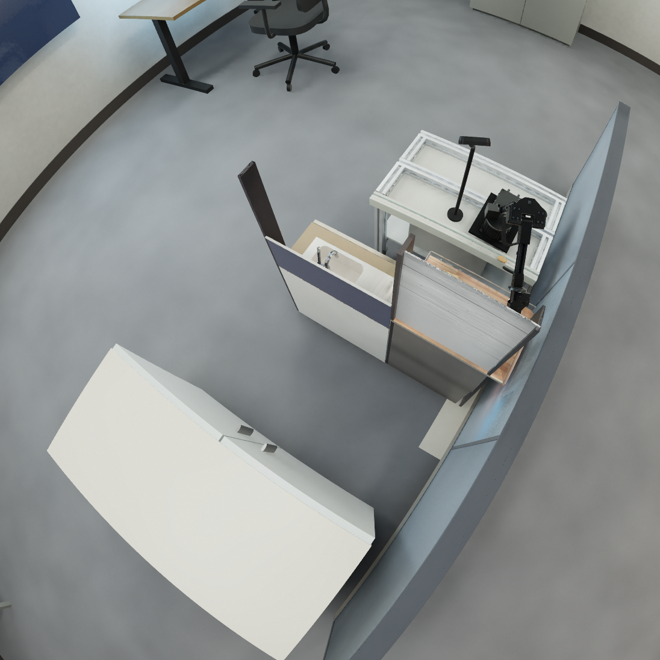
From this vantage point, how far off is pixel [430, 105]? (Unit: cm) Number only. -> 217
which one is more distant pixel [249, 200] or pixel [367, 450] -> pixel [367, 450]
So how far away from us is pixel [557, 615] in this picture? (Unit: cm) Number only. -> 121
From the camera, how far is pixel [564, 515]? (Unit: cm) Number only. -> 136
How far is pixel [370, 338] from where the picture was taken? (Unit: cm) Number only. -> 149
Is pixel [647, 271] nearer than 69cm to the camera or not? Reply YES or NO. -> NO.
What is the Euclidean distance between pixel [370, 338] and pixel [367, 450]? (Unit: cm) Number only. -> 46
